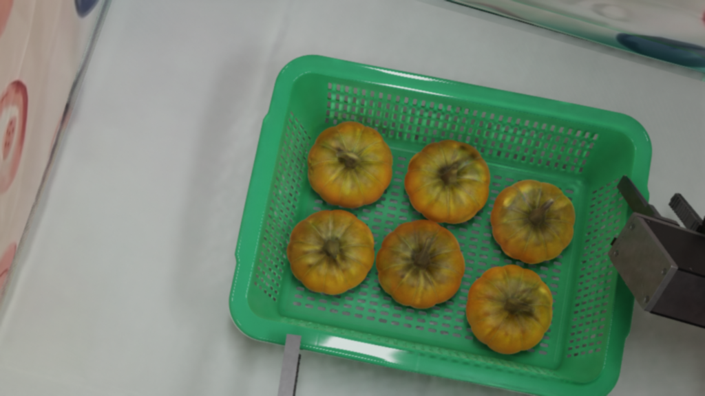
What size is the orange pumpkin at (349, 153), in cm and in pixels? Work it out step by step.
Physical size ~ 8.2 cm
Edges: (349, 121), (349, 208)
Size in pixels = 208 - 121 = 87 px
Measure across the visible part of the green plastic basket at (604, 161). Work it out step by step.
Physical size ~ 26.4 cm
Edges: (416, 373), (472, 84)
Size in pixels = sqrt((472 - 416)**2 + (373 - 84)**2) = 294 px
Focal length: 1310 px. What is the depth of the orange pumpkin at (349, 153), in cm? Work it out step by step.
Distance = focal length * physical size / size in pixels = 1310 * 8.2 / 87 = 123.5 cm
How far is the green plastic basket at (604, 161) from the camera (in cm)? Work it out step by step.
Distance = focal length * physical size / size in pixels = 1310 * 26.4 / 294 = 117.6 cm
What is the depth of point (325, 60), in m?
1.190
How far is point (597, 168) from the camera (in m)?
1.237
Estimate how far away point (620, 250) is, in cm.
103.0
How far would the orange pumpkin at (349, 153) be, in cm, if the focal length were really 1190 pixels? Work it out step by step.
Distance = focal length * physical size / size in pixels = 1190 * 8.2 / 87 = 112.2 cm
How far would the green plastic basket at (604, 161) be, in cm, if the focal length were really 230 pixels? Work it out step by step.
Distance = focal length * physical size / size in pixels = 230 * 26.4 / 294 = 20.7 cm
